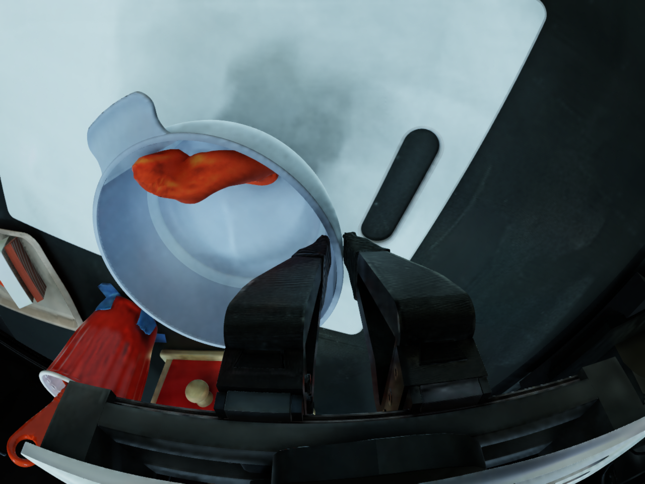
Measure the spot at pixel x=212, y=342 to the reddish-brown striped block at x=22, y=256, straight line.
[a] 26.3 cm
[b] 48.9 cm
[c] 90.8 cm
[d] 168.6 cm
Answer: a
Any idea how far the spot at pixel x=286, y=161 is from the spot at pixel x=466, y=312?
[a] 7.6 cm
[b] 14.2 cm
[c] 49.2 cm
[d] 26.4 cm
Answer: a
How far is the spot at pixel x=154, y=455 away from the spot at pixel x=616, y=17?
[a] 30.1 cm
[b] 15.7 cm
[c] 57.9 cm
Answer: a
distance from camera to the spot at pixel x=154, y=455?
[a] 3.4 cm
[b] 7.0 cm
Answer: b
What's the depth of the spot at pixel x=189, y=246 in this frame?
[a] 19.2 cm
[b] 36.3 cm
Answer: a
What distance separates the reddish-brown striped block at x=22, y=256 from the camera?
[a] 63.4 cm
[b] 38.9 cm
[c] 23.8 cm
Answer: c
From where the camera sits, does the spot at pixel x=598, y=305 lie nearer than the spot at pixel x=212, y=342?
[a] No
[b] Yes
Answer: a
